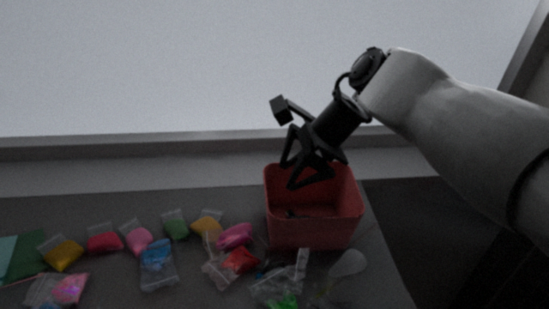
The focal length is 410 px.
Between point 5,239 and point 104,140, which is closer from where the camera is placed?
point 5,239

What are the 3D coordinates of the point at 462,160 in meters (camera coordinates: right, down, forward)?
(0.164, 0.006, 0.355)

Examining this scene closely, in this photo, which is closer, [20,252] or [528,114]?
[528,114]

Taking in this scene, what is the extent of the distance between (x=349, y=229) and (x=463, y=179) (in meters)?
0.369

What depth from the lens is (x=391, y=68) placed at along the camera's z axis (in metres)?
0.510

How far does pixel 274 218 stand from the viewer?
671 mm

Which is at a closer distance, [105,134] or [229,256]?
[229,256]

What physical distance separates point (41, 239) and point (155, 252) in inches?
8.58

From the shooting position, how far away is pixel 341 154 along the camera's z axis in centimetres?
63.3

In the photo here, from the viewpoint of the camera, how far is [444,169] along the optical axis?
1.268ft

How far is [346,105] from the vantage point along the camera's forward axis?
594mm

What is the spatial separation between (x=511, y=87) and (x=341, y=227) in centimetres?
58.2

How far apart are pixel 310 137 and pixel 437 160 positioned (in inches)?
10.18

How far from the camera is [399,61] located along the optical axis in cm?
50.1

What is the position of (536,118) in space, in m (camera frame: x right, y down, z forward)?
(0.209, -0.028, 0.325)

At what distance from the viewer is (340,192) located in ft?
2.683

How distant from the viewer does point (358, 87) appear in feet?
1.893

